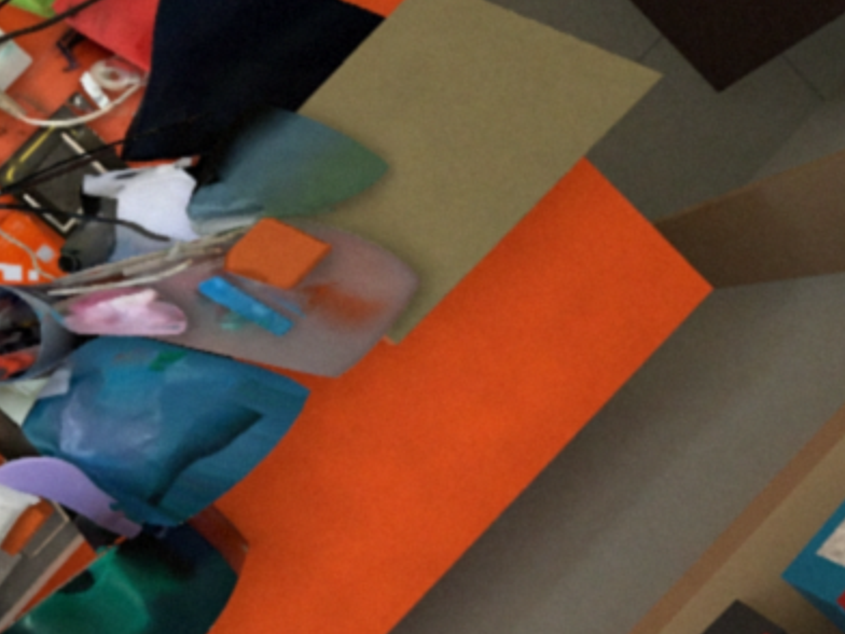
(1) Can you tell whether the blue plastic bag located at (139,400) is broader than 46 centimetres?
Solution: Nope.
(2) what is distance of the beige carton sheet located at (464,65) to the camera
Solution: 54.6 centimetres.
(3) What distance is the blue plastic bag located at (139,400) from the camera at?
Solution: 52.4 centimetres.
